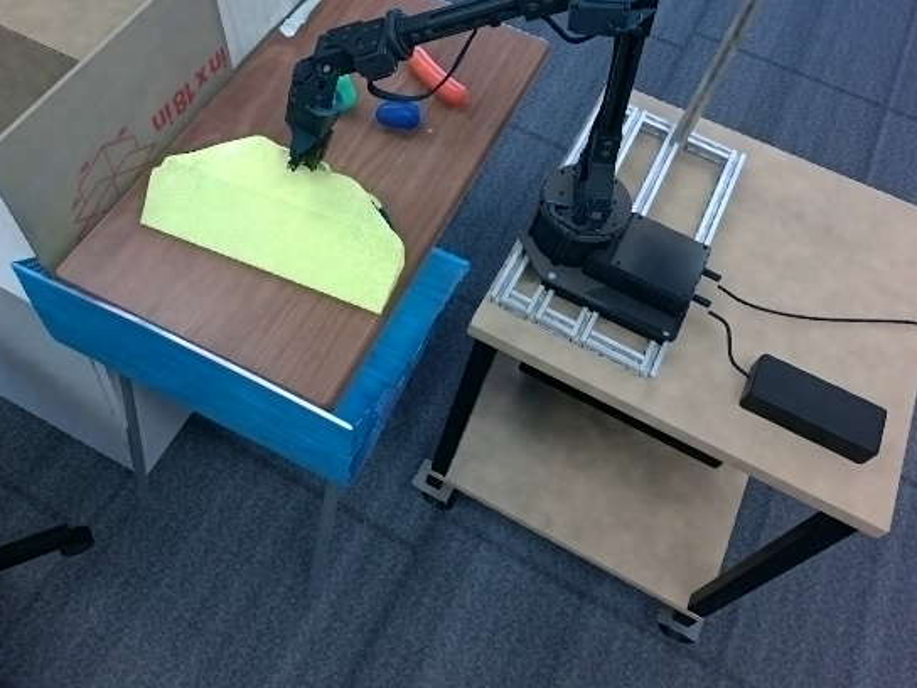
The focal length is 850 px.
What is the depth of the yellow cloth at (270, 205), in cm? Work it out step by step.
Physical size: about 29.9 cm
Edges: (162, 164), (404, 257)
Apparent size = sqrt((404 - 162)^2 + (257 - 164)^2) = 259 px
Distance from the camera = focal length * physical size / apparent size = 850 * 29.9 / 259 = 98.1 cm
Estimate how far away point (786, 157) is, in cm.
116.5
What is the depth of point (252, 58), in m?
1.145
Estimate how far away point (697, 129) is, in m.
1.184
